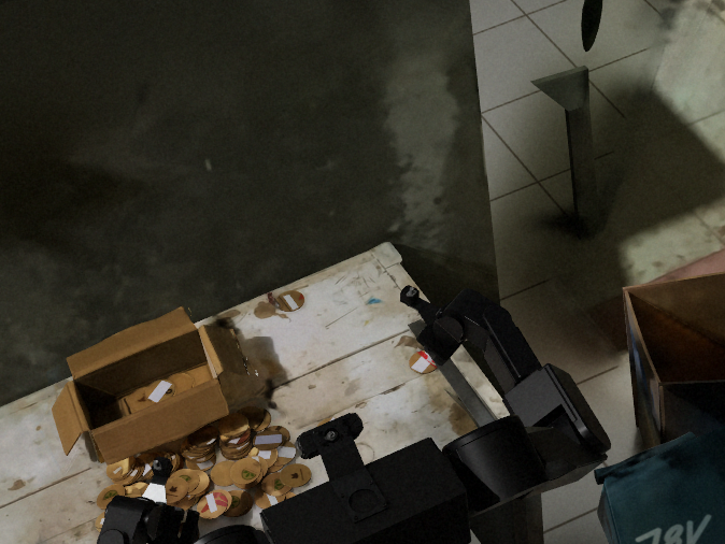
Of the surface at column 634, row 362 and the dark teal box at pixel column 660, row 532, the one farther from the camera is the surface at column 634, row 362.
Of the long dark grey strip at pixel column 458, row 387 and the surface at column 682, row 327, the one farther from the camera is the surface at column 682, row 327.
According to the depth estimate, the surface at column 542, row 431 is 241 cm from the camera.
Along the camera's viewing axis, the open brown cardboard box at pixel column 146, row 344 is 293 cm out.
